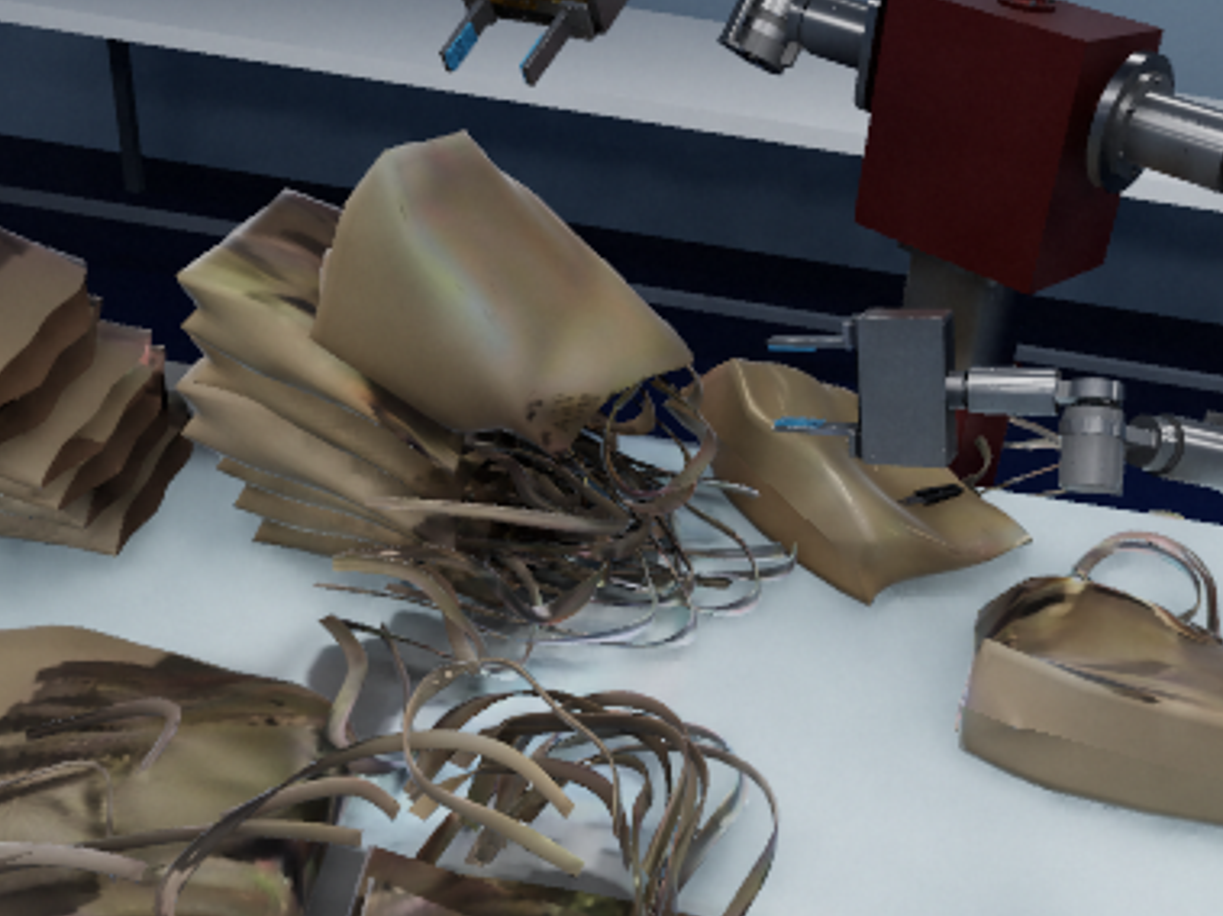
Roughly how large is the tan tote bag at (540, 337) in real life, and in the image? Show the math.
Physical size ≈ 42.9 cm
Edge pixels: (345, 207), (716, 454)
Size in pixels = √((716 − 345)² + (454 − 207)²) = 446 px
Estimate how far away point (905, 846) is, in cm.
115.2
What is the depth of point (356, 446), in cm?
123.0
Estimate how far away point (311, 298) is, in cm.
125.2
